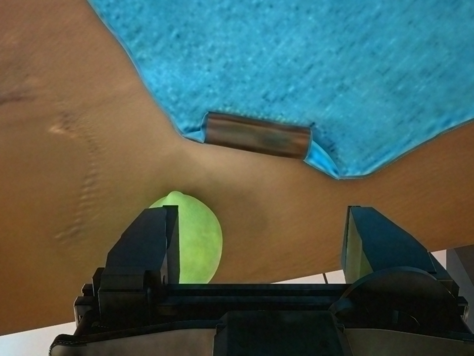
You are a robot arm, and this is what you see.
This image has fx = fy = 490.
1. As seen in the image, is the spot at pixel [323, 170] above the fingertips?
yes
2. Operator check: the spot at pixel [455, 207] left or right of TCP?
right
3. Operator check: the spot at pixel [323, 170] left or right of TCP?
right
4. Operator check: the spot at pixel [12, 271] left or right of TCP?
left
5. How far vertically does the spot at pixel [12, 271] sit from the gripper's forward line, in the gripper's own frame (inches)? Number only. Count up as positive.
-2.8
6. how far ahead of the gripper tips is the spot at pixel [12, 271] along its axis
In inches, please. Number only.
4.1
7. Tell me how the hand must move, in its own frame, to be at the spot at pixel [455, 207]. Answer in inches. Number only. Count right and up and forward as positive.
[4.4, -1.1, 3.8]
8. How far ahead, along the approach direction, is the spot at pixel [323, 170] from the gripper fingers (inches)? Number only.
3.0
